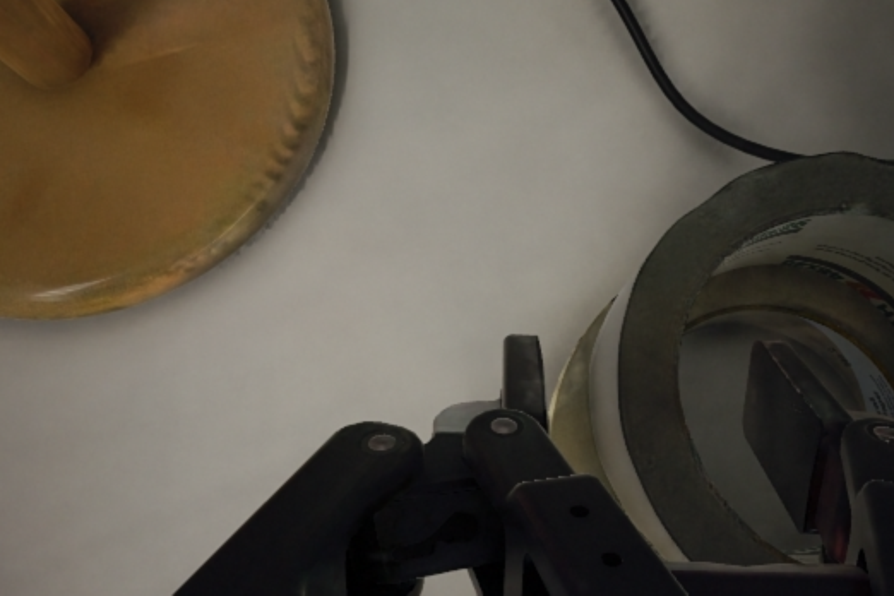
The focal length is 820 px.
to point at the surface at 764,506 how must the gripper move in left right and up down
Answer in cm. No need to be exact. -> right: 5, down: 6
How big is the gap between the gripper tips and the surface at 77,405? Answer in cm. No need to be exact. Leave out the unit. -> 17
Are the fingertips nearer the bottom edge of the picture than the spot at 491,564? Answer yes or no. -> no
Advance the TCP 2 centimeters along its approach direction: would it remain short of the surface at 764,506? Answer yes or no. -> yes
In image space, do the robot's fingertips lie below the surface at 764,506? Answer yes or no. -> no
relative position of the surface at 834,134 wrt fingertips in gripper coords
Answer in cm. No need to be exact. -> right: 8, up: 4, forward: 10
